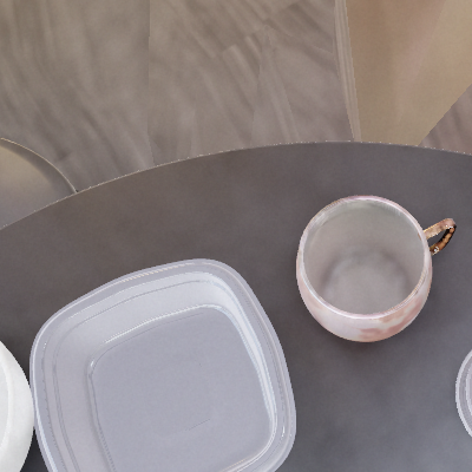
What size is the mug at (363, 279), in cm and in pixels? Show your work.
True span ~ 9.9 cm
Edges: (346, 338), (388, 200)
Apparent span = sqrt((388 - 346)**2 + (338 - 200)**2) = 144 px
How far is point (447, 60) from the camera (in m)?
1.516
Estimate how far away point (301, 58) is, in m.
1.537
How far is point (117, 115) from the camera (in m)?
1.506
